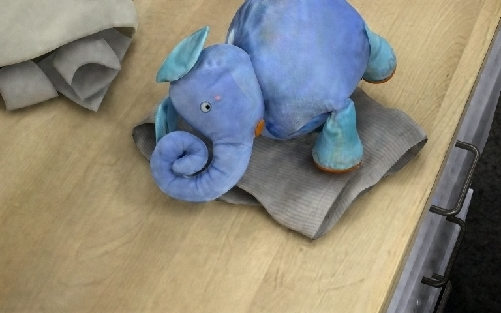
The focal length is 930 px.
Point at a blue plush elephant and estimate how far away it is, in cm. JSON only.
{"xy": [235, 89], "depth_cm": 81.7}
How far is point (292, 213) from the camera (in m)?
0.858
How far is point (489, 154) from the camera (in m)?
2.010
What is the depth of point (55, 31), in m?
0.958
